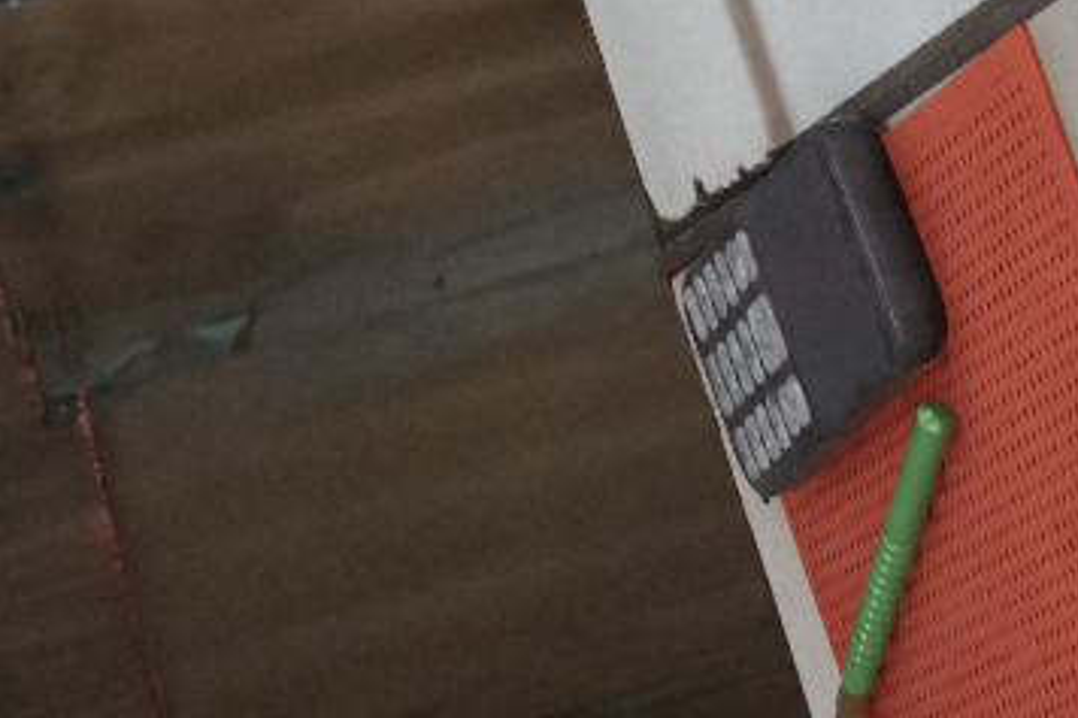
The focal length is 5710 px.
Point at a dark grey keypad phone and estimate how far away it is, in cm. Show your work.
Location: (843, 337)
Edge pixels: (765, 179), (859, 432)
Size in the image = sqrt((859 - 765)**2 + (432 - 179)**2) = 270 px
True size ~ 5.1 cm
Depth = focal length * true size / size in the image = 5710 * 5.1 / 270 = 107.9 cm
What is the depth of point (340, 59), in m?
2.123
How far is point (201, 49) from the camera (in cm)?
211.0
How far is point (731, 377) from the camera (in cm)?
110.5
